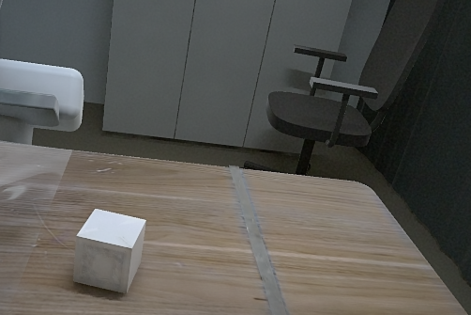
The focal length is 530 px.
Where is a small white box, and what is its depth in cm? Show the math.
Location: (102, 243)
Opposite edges: (99, 287), (116, 213)
Span in pixels = √((116 - 99)² + (287 - 213)²) = 76 px
True span ≈ 7.4 cm
Depth = focal length × true span / span in pixels = 530 × 7.4 / 76 = 51.6 cm
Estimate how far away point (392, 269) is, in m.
0.628
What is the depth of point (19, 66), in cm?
100.9
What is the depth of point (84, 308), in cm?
47.9
